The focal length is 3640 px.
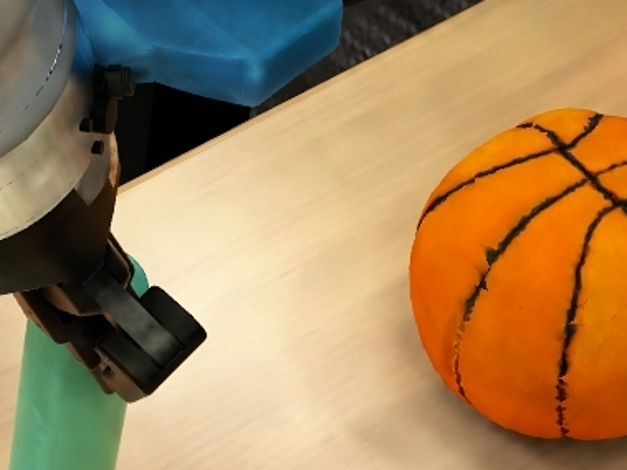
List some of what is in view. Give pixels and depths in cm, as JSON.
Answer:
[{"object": "orange ball", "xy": [512, 260], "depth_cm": 141.7}]

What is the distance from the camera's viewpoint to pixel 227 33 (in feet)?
3.45

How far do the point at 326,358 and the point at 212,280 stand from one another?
0.06m

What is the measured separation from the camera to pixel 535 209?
1423 mm

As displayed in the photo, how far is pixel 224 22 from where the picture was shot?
105.3 cm

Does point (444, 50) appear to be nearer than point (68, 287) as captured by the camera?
No

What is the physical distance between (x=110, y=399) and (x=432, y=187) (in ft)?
1.23

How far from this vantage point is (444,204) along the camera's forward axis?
1448 millimetres

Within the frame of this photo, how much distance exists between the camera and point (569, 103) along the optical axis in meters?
1.60

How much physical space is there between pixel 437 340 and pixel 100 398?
265 mm

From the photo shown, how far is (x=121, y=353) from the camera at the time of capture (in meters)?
1.11

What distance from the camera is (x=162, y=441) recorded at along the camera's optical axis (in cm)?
146.4

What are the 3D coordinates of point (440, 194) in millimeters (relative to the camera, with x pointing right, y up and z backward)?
(51, 16, -1457)

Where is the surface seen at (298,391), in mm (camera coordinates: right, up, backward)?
(-6, -64, -1487)

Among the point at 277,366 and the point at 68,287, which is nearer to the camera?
the point at 68,287

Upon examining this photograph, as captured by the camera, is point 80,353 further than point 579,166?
No

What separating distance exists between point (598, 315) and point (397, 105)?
0.711 feet

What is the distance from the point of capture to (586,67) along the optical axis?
5.300 ft
